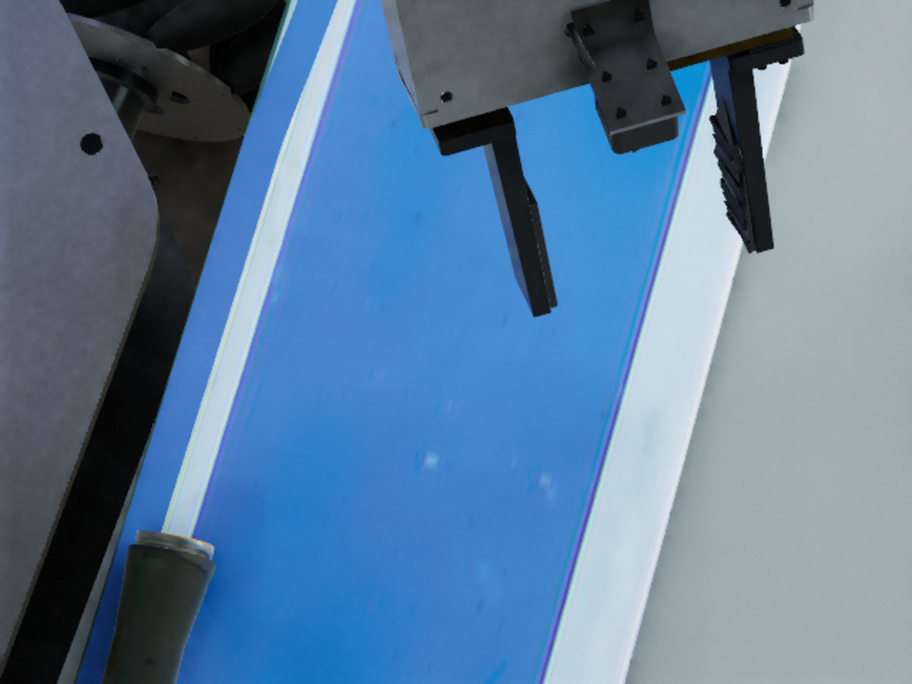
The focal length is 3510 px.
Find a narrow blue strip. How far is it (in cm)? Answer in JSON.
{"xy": [223, 277], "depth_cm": 137.2}
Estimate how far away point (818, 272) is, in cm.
136.3
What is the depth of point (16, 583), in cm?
180.3
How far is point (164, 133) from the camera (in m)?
2.178
